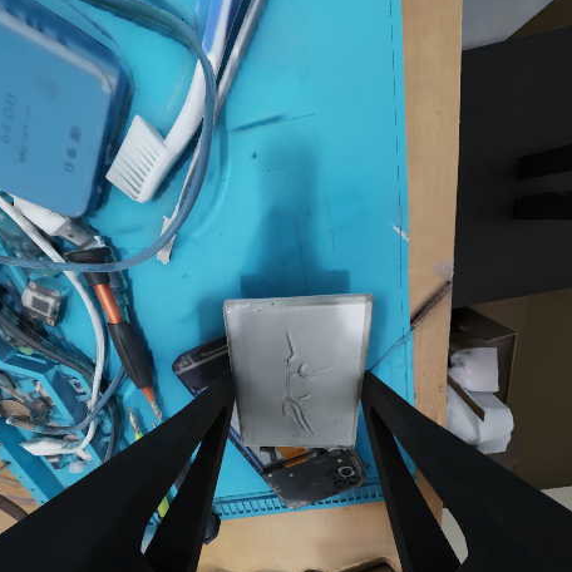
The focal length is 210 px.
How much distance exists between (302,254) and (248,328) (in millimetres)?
53

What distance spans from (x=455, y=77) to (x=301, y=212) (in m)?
0.090

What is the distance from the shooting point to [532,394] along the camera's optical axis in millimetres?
998

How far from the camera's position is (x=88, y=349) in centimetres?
14.2

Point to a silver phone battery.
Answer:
[319,363]

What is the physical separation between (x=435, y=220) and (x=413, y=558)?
0.134 meters

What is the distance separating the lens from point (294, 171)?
0.351 feet

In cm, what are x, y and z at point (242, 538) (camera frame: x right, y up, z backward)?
(-4.0, -24.2, -20.7)

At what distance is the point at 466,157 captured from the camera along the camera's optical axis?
19.57 inches

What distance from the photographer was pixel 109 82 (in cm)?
9.2

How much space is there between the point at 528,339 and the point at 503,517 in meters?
1.370

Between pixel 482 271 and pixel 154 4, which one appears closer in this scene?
pixel 154 4

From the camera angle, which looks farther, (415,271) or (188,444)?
(415,271)

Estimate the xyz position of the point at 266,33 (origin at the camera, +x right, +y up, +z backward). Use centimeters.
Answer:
(-0.8, 10.7, -9.1)

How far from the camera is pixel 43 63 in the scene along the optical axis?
8.6 centimetres

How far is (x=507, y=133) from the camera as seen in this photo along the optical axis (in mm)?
479

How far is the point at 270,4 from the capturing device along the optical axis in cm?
8.8

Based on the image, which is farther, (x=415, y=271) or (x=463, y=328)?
(x=463, y=328)

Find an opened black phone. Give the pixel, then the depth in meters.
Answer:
[302, 487], 0.166 meters
